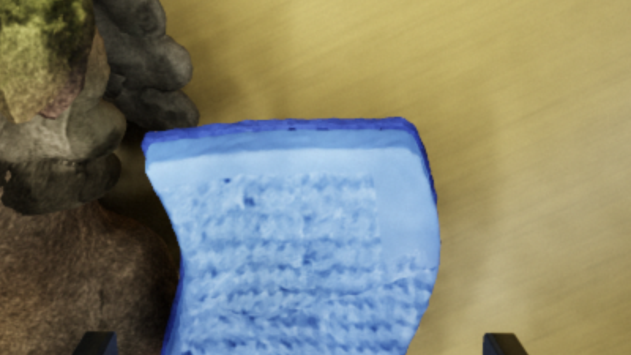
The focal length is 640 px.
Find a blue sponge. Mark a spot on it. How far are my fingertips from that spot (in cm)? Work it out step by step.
Where the fingertips would meet: at (298, 343), depth ≈ 16.2 cm
Blue sponge: at (316, 302), depth ≈ 15.5 cm
Forward = object depth - fingertip depth = 15.5 - 16.2 = -0.7 cm
Right of the fingertips ≈ 0.4 cm
Down from the fingertips ≈ -1.2 cm
Total distance = √(forward² + right² + down²) = √((-0.7)² + 0.4² + (-1.2)²) = 1.4 cm
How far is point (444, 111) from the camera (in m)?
0.20
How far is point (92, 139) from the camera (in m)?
0.14
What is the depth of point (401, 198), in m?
0.14
